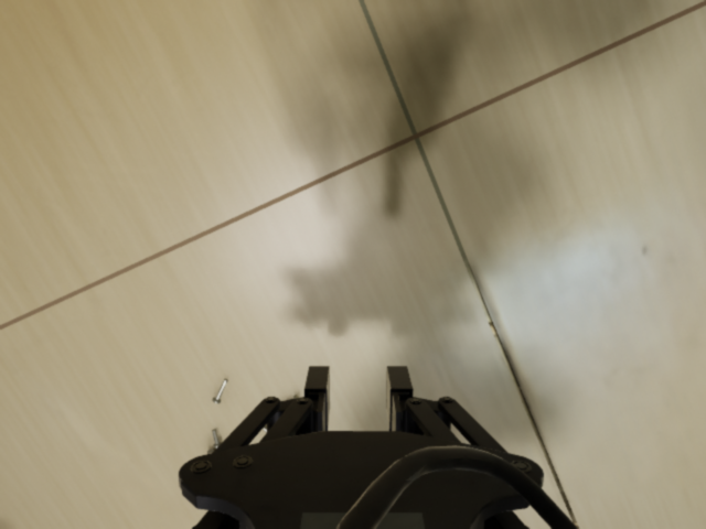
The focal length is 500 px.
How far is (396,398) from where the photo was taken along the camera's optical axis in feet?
0.556

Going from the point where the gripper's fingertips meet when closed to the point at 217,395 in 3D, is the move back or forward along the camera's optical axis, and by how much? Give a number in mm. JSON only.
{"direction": "forward", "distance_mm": 60}

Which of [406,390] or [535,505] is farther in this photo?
[406,390]

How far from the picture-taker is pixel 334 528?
104 mm

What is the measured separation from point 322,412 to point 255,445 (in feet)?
0.104

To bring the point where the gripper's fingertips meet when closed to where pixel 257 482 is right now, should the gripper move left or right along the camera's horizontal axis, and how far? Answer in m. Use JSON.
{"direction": "left", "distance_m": 0.025}

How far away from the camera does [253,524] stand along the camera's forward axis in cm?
10.6

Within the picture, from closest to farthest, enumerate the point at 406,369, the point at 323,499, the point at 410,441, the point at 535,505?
the point at 535,505 < the point at 323,499 < the point at 410,441 < the point at 406,369

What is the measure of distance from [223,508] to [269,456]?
1.8cm

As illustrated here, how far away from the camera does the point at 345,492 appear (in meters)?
0.116

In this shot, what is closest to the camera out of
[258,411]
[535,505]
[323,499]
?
[535,505]

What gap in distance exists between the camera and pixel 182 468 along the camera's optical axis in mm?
125

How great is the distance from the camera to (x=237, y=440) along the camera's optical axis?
14.2 centimetres

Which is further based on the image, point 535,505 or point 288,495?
point 288,495

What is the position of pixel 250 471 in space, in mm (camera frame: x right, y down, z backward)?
(-25, 51, -124)

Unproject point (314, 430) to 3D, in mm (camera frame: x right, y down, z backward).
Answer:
(-13, 55, -167)

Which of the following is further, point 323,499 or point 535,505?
point 323,499

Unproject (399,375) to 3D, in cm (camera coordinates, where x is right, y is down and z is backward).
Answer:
(1.7, 4.1, -18.4)

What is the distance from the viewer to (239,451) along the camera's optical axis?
5.20 inches

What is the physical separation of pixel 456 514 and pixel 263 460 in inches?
1.95

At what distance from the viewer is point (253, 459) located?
0.422ft

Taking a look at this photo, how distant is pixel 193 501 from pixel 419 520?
2.05 inches

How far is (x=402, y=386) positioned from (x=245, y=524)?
0.078m

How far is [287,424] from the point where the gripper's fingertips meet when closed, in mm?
49

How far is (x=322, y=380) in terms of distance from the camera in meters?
0.180

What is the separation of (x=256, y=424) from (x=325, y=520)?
50 millimetres

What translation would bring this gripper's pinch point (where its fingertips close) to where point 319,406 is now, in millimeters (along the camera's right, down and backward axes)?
(-13, -1, 30)
